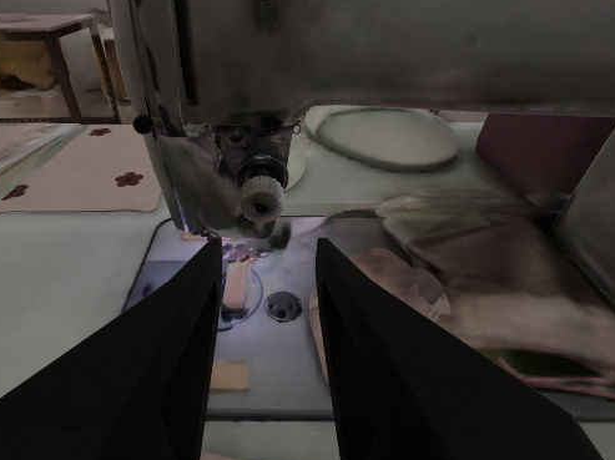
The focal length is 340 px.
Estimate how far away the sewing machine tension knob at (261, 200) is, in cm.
13.9
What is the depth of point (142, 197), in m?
0.36
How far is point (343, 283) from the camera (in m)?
0.08
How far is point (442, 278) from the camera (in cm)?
23.6
